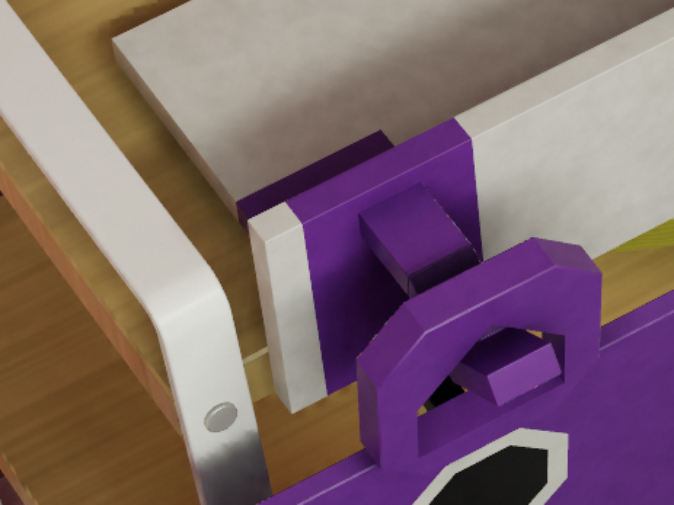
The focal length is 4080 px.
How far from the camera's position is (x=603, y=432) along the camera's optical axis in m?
0.699

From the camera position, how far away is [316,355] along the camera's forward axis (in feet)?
2.237

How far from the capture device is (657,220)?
70.7 centimetres

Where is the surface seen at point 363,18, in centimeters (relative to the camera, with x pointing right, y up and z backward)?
(0.5, 4.2, -72.4)

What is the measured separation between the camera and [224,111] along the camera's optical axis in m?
0.713

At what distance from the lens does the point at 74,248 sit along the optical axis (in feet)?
2.312

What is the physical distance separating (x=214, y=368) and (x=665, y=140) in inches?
3.42

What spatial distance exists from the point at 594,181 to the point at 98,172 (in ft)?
0.275

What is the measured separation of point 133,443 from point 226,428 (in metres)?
0.202

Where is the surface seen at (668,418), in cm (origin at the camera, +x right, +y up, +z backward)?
(5.8, -2.9, -70.8)

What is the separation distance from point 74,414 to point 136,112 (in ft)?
0.600

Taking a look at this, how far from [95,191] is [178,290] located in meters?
0.026

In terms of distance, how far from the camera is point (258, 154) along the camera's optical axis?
0.706 metres

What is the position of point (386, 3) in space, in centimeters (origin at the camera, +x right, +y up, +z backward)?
(0.9, 4.4, -72.6)

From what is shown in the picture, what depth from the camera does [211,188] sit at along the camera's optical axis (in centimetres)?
71.0

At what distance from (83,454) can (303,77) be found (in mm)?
193

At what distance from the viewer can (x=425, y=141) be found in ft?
2.181

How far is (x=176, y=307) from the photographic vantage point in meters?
0.664
